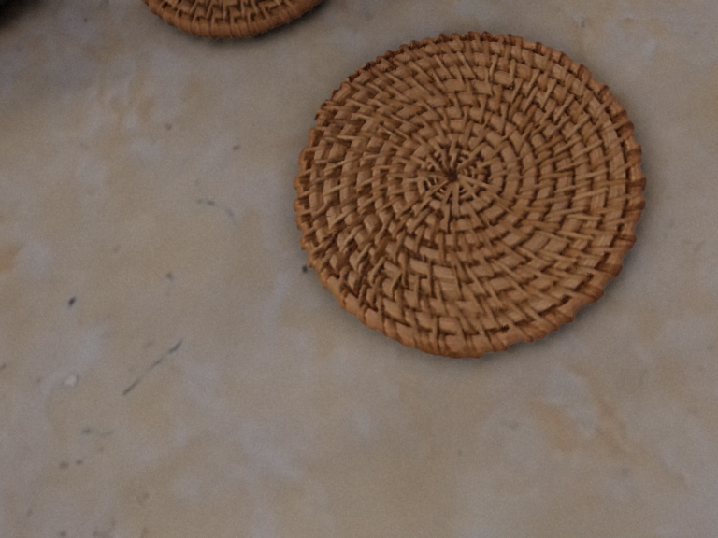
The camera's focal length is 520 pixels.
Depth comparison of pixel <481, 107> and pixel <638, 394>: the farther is pixel <481, 107>.
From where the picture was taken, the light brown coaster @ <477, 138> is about 160mm away.
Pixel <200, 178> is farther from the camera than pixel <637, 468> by 52mm.
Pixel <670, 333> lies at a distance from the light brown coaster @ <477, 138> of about 80mm.
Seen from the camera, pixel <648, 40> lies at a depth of 164mm.
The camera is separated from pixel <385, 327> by 151mm.
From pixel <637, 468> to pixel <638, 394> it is 19mm.
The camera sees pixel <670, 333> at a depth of 140mm.
